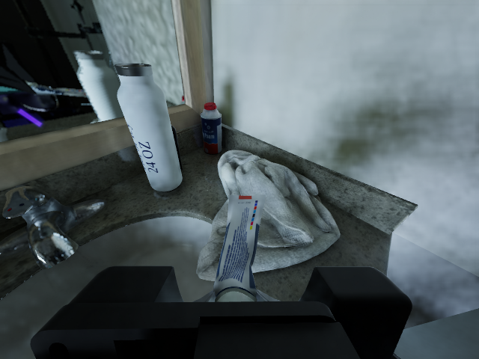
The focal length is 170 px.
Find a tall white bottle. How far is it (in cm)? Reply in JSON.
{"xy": [149, 144], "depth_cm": 31.0}
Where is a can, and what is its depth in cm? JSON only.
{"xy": [212, 123], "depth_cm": 48.0}
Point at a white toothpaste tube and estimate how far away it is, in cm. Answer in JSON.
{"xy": [240, 261], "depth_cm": 15.7}
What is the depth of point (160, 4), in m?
0.335
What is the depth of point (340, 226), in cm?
36.2
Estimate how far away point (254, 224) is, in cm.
19.0
